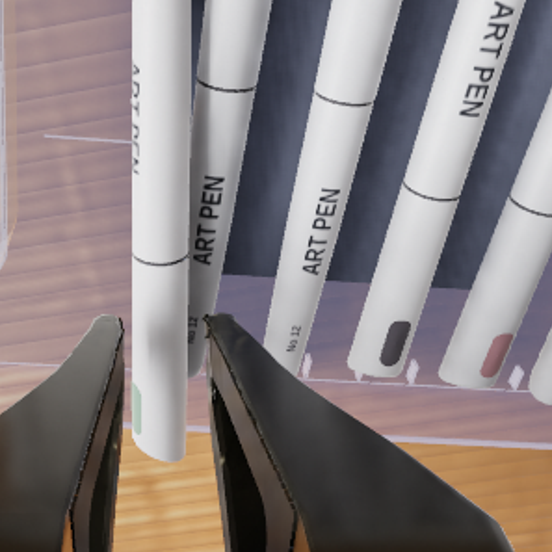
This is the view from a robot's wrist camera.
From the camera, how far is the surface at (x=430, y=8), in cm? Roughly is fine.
14

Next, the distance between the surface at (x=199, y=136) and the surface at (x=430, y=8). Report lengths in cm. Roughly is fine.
5

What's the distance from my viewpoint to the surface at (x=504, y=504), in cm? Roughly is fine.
24

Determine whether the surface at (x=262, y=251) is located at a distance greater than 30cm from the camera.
no

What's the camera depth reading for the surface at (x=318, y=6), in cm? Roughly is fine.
13

